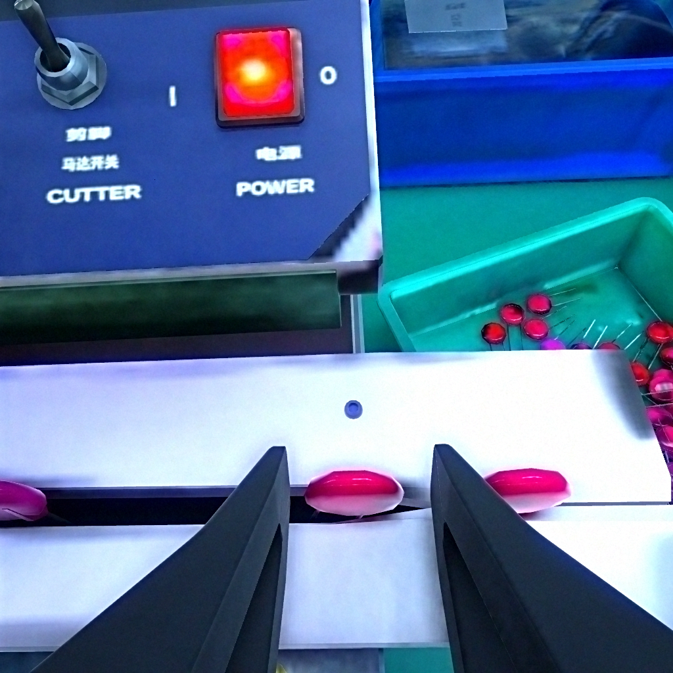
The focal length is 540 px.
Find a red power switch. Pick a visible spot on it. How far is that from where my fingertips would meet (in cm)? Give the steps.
Where the fingertips would meet: pixel (360, 468), depth ≈ 11.1 cm
Red power switch: pixel (258, 68), depth ≈ 13.8 cm
Ahead = object depth − fingertip depth = 13.8 − 11.1 = 2.7 cm
Right of the fingertips ≈ -2.5 cm
Down from the fingertips ≈ -9.5 cm
Total distance = √(ahead² + right² + down²) = √(2.7² + (-2.5)² + (-9.5)²) = 10.2 cm
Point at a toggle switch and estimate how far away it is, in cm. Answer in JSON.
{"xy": [43, 37], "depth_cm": 13.0}
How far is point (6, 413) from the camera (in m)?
0.130
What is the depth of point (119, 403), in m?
0.130
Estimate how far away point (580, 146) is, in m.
0.484
